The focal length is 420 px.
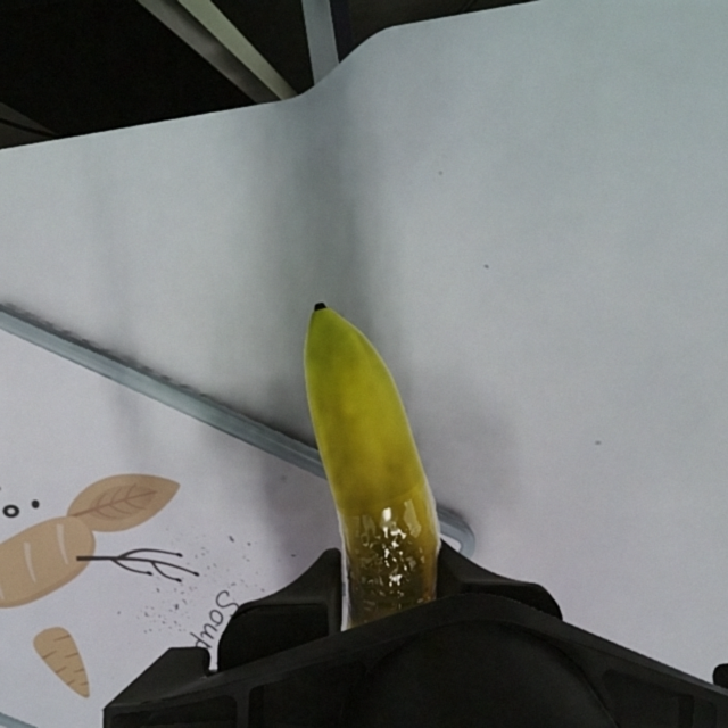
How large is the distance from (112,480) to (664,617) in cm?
32.4

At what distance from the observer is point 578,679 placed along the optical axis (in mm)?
81

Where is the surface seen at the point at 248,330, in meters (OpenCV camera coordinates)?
(-0.062, -0.018, 0.225)

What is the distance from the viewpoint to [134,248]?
0.719 ft

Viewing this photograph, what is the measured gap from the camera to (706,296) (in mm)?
224

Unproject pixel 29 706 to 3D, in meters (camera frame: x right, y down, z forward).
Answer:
(-0.192, 0.196, 0.241)

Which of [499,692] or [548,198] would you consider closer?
[499,692]

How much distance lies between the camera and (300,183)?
8.48 inches

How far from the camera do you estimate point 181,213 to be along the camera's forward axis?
21.7cm

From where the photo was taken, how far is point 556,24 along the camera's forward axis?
20.6 cm

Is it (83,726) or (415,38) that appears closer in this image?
(415,38)

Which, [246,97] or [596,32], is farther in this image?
[246,97]

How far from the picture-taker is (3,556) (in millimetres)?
228

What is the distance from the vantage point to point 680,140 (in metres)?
0.21

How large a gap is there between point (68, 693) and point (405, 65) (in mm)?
386

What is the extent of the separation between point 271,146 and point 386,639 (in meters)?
0.21

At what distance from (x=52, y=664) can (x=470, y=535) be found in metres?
0.25
